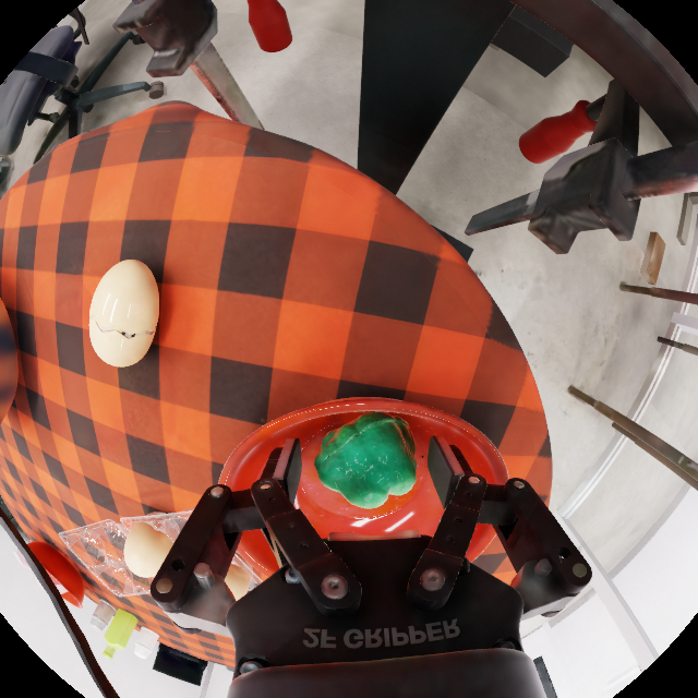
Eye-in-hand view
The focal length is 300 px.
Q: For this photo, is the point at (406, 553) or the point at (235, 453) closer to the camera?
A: the point at (406, 553)
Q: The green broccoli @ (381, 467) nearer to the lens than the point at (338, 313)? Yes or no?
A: yes
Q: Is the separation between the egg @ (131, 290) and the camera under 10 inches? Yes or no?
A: yes
